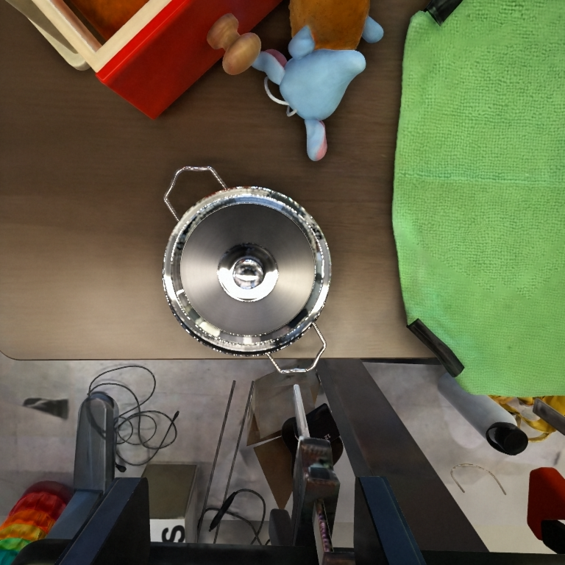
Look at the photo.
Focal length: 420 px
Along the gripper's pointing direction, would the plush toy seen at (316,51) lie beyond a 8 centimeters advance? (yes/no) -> Yes
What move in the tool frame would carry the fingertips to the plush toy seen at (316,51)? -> Right by 2.6 centimeters; up by 17.4 centimeters; forward by 14.2 centimeters
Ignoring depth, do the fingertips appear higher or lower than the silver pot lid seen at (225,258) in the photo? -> Lower
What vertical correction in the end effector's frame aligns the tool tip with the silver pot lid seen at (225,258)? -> Up by 5.9 centimeters
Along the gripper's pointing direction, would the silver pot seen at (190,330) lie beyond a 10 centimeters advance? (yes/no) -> Yes
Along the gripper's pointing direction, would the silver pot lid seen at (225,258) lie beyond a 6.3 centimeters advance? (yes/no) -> Yes
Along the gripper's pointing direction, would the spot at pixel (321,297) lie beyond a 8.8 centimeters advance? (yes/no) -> Yes
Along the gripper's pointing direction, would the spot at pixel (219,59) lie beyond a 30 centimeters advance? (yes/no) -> No
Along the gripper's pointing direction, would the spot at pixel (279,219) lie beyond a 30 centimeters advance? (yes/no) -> No
